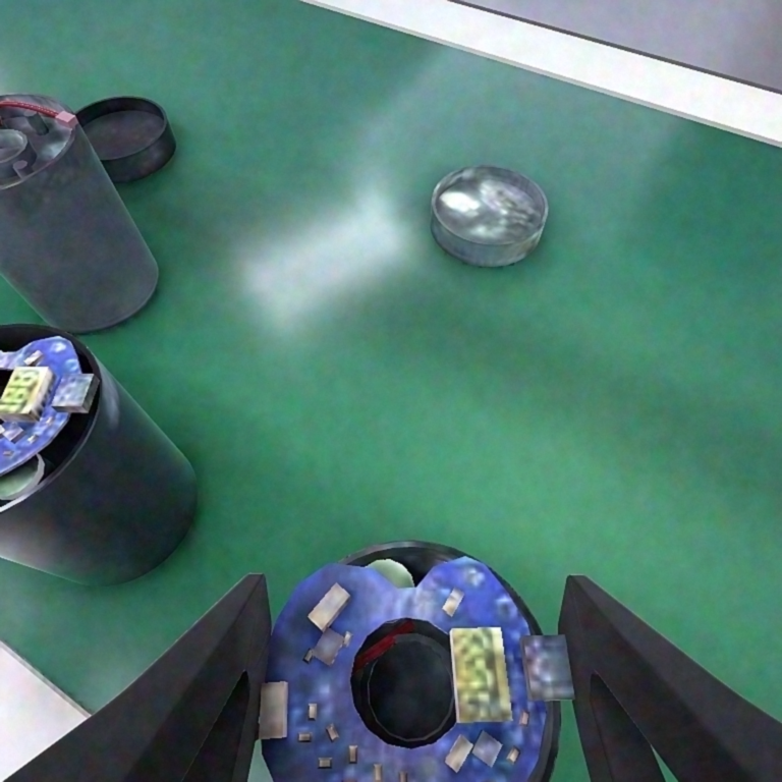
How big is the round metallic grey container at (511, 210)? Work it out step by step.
Actual size ~ 5.7 cm
Edge pixels: (430, 207), (544, 223)
Apparent size = sqrt((544 - 430)**2 + (223 - 207)**2) = 115 px
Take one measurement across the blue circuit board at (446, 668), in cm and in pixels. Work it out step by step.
Actual size ~ 5.2 cm
Edge pixels: (266, 668), (569, 668)
Apparent size = 569 - 266 = 303 px
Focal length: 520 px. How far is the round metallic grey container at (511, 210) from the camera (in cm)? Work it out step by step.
Distance = focal length * actual size / apparent size = 520 * 5.7 / 115 = 25.8 cm
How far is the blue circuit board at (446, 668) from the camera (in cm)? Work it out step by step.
Distance = focal length * actual size / apparent size = 520 * 5.2 / 303 = 8.9 cm
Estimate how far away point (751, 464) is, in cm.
21.3
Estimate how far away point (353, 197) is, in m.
0.292
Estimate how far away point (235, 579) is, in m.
0.191
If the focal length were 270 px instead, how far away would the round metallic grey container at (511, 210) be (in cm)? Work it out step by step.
Distance = focal length * actual size / apparent size = 270 * 5.7 / 115 = 13.4 cm
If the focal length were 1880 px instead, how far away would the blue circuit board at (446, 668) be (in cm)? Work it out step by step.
Distance = focal length * actual size / apparent size = 1880 * 5.2 / 303 = 32.3 cm
